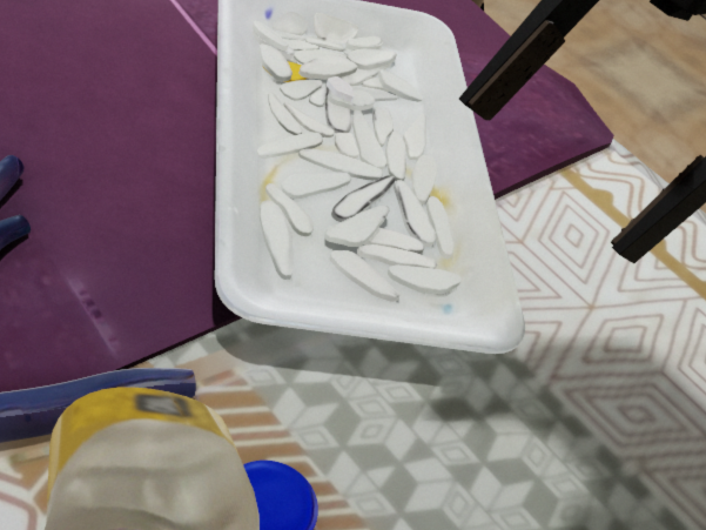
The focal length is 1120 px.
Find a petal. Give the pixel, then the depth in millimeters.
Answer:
(408,199), 628 millimeters

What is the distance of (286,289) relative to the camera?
558 mm

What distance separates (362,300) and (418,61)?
0.22 m

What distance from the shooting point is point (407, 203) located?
62.5 cm

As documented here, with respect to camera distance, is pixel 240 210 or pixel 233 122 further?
pixel 233 122

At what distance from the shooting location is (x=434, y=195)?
0.64 meters

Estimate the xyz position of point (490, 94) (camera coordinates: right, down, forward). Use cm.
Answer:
(5.6, -7.0, 45.9)

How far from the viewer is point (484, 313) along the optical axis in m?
0.57

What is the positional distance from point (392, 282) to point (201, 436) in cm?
21.1

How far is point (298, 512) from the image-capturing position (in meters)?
0.47

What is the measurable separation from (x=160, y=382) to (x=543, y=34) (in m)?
0.22

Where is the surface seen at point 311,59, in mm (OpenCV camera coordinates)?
(-26, -129, 698)

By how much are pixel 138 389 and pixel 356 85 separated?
1.083 feet

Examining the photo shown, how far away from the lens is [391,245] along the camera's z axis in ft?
1.96

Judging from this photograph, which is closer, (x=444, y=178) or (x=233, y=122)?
(x=233, y=122)

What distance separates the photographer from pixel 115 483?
366mm

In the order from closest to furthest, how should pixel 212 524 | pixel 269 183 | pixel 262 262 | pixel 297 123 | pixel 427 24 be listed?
pixel 212 524
pixel 262 262
pixel 269 183
pixel 297 123
pixel 427 24

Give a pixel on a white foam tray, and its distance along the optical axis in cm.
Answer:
(241, 195), 57.9 cm

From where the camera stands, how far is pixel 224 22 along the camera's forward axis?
67.1 cm
